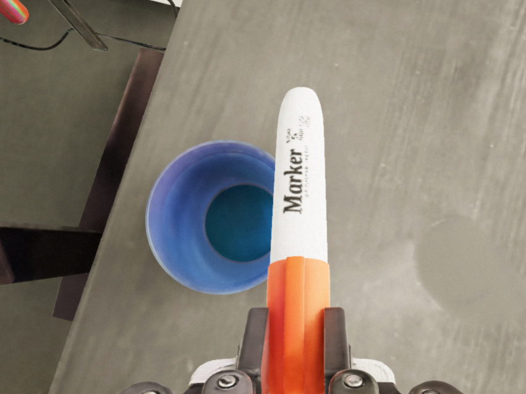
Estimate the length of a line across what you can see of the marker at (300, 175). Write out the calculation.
Actual span ~ 2.1 cm
Endpoints: (274, 175), (324, 175)
Span in pixels = 324 - 274 = 50 px
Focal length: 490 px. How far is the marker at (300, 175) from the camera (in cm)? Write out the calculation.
Depth = focal length * actual span / span in pixels = 490 * 2.1 / 50 = 20.6 cm
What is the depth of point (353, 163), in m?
0.325
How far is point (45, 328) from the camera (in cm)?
103.2
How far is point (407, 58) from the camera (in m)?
0.337
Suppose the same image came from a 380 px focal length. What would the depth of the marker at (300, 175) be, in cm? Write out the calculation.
Depth = focal length * actual span / span in pixels = 380 * 2.1 / 50 = 16.0 cm
